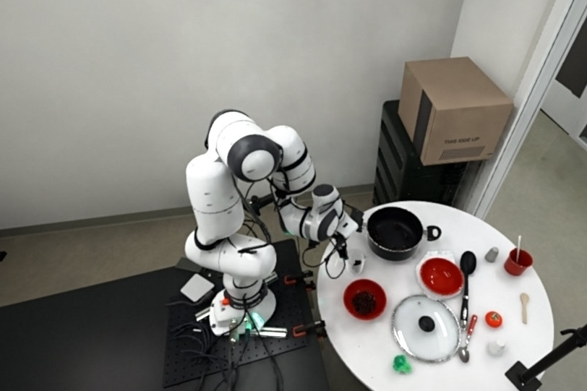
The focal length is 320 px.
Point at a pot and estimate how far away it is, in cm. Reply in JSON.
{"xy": [387, 232], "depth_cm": 147.6}
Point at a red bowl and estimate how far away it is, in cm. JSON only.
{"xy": [363, 282], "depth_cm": 125.8}
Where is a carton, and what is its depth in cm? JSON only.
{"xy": [440, 111], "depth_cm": 128.5}
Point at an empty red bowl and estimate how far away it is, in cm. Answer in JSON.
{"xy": [446, 282], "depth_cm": 127.5}
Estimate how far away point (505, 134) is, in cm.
146.0
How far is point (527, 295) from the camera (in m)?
1.243
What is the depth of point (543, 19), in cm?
116.5
